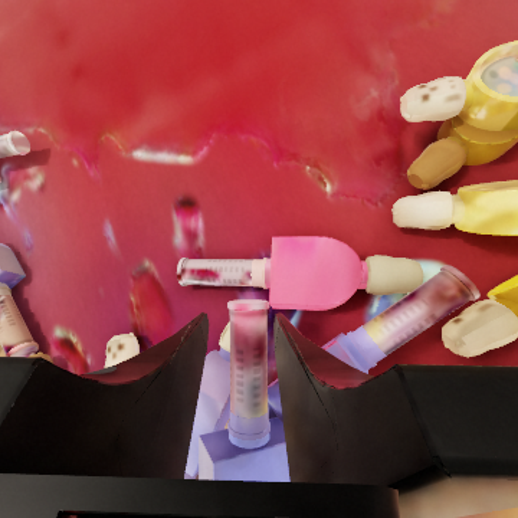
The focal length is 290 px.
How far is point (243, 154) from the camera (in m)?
0.271
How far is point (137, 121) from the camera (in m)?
0.310
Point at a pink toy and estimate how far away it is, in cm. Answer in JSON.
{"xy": [314, 258], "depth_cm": 20.3}
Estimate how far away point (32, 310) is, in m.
0.270
